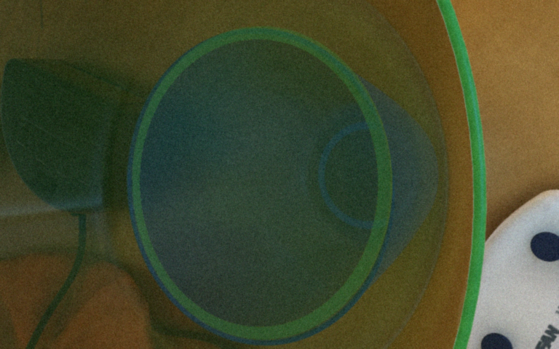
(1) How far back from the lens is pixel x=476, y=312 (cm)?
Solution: 14.7 cm
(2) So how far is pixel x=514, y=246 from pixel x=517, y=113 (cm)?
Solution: 5.0 cm
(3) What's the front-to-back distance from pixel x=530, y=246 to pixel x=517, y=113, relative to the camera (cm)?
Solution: 2.9 cm
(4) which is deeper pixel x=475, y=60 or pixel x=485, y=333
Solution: pixel x=475, y=60
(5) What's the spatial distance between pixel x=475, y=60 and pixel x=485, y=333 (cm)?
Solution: 8.9 cm
